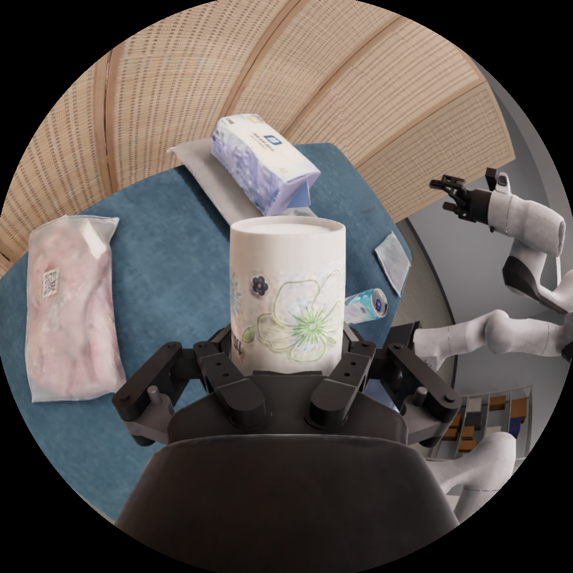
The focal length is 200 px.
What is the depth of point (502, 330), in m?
0.326
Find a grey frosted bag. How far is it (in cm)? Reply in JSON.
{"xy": [207, 173], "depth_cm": 33.9}
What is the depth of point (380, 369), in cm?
9.8
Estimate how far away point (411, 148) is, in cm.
83.6
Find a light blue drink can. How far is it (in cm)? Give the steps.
Position in the image: (374, 302)
Edges: (361, 292), (367, 321)
Size in pixels = sqrt((367 - 361)**2 + (321 - 292)**2) = 30 px
Real size ~ 5.3 cm
Distance = focal length * real size / size in pixels = 200 * 5.3 / 30 = 35.3 cm
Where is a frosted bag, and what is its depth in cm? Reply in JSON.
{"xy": [72, 314], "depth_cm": 15.5}
